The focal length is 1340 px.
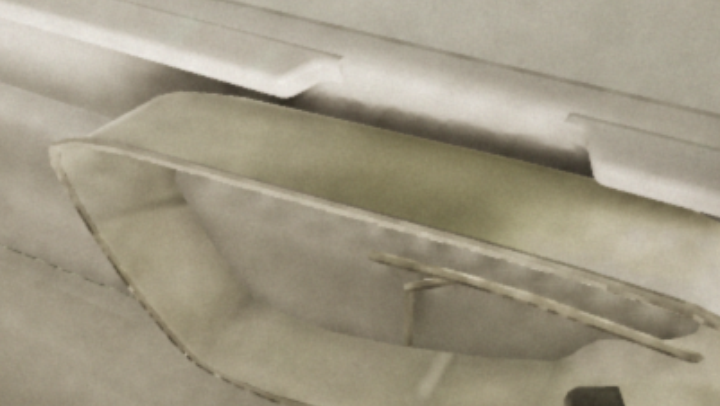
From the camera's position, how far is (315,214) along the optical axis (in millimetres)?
267

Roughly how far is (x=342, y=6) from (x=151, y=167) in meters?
0.158

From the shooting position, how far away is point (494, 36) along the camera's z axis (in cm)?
39.7

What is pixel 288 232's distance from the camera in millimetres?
276

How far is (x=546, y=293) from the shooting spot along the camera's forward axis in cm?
24.0

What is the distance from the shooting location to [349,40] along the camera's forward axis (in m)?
0.235

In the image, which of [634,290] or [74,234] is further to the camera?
[74,234]

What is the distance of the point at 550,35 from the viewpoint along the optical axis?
0.392 m

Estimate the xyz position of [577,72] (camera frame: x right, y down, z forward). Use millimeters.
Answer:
(61, -37, 378)

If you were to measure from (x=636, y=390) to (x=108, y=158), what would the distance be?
4.60 inches

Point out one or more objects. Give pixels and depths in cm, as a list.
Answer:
- translucent dish [133, 162]: 27.8 cm

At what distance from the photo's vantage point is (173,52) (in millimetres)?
247

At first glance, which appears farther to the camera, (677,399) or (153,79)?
(153,79)

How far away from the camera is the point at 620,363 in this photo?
23.2 centimetres

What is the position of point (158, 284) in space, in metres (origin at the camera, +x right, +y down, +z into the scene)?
(-0.045, 0.018, 0.298)

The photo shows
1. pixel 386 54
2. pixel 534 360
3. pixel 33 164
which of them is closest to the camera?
pixel 386 54

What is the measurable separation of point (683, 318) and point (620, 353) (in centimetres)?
1.4

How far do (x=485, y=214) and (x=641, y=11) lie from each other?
199 mm
